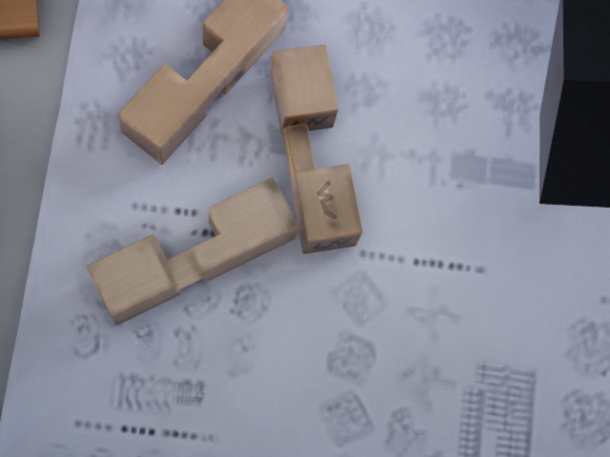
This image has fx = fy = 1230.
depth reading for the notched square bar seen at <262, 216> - 41.6 centimeters.
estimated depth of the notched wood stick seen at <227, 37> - 43.2 centimeters.
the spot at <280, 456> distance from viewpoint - 41.4 centimeters.
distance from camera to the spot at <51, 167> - 43.6 centimeters.
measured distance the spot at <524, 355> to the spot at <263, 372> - 9.2 centimeters.
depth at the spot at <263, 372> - 42.2 centimeters.
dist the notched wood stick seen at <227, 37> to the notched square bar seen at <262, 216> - 6.6 centimeters.
